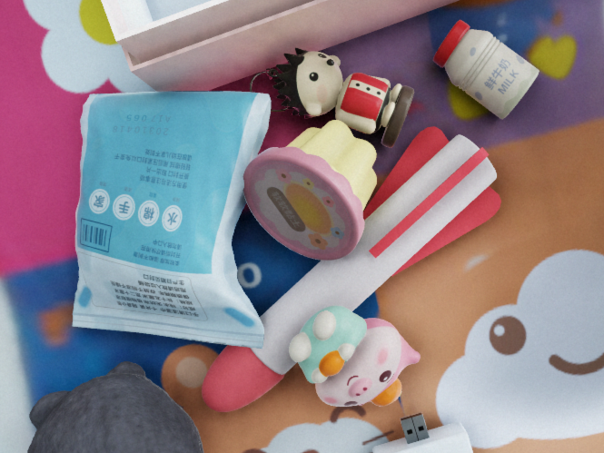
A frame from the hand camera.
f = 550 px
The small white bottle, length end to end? About 4.4 centimeters
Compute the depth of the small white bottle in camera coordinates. About 24.5 centimeters
